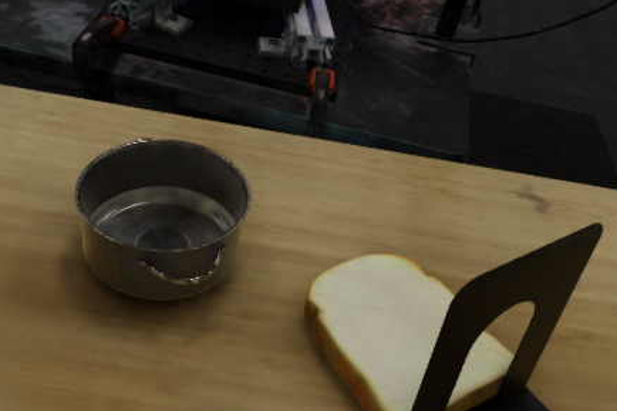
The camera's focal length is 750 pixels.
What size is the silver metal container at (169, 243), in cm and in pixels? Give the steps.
Physical span ≈ 10.7 cm
Opposite edges: (81, 219), (244, 219)
Apparent span = 244 − 81 = 163 px
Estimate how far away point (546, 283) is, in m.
0.422
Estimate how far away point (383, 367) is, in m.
0.476
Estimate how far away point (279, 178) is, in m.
0.646
